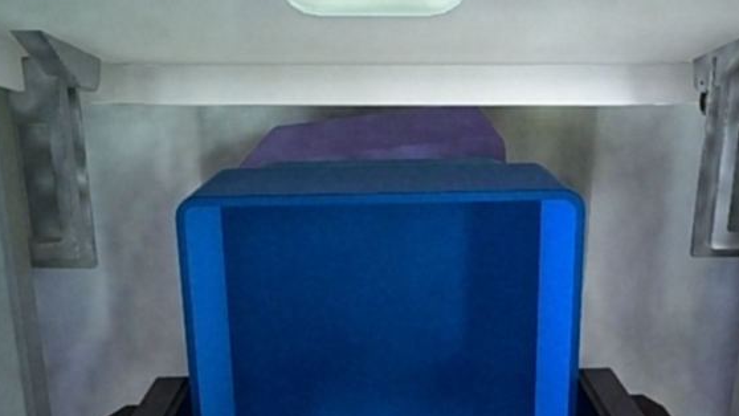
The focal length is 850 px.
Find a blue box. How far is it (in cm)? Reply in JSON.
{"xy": [351, 370], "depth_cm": 17.4}
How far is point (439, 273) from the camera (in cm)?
16.9
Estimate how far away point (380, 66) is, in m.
0.149
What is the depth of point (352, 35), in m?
0.121
